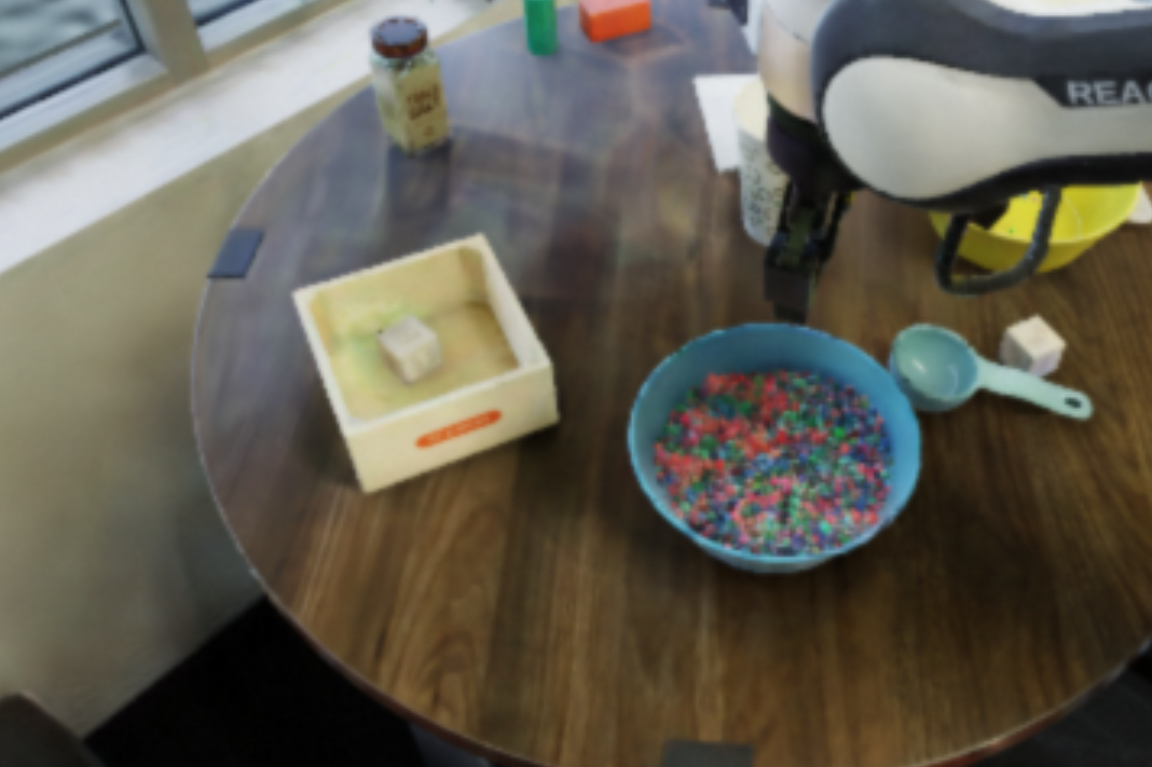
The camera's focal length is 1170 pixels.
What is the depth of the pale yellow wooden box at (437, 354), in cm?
71.7
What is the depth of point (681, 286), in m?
0.878
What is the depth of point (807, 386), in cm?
76.4
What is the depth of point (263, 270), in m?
0.873
